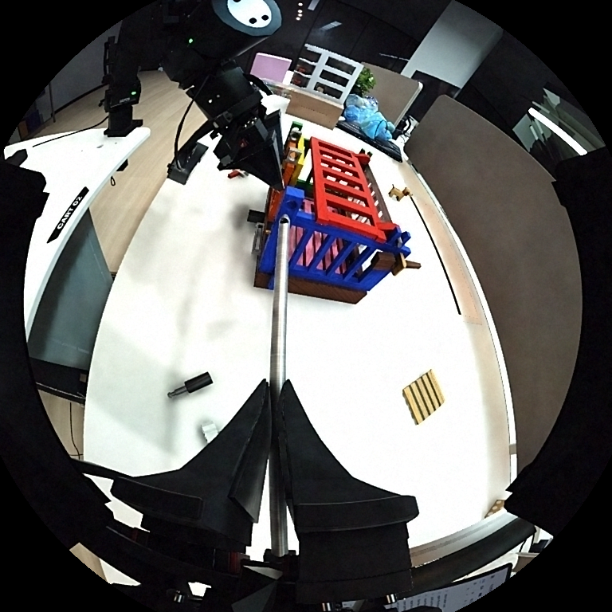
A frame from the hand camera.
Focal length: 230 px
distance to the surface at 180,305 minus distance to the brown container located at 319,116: -37 cm
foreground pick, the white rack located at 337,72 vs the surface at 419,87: the white rack located at 337,72
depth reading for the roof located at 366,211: 21 cm
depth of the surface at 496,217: 42 cm
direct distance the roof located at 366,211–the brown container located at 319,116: 65 cm
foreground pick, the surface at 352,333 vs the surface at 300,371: the surface at 300,371
